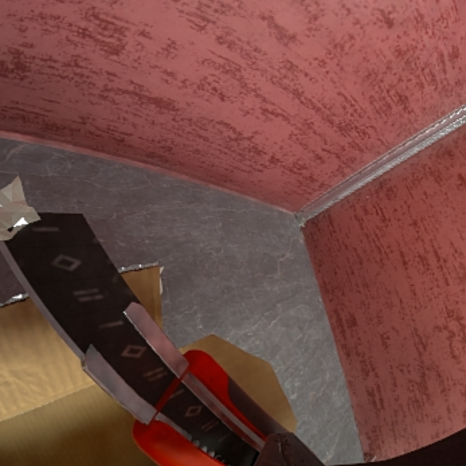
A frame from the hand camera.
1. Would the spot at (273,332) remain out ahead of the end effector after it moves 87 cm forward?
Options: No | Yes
No
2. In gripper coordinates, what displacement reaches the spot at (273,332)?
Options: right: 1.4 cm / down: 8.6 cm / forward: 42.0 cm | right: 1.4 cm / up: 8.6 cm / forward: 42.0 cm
right: 1.4 cm / down: 8.6 cm / forward: 42.0 cm
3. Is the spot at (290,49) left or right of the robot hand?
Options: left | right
right
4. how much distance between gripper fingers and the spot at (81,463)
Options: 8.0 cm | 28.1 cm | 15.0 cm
28.1 cm
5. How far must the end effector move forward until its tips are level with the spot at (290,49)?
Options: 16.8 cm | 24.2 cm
24.2 cm
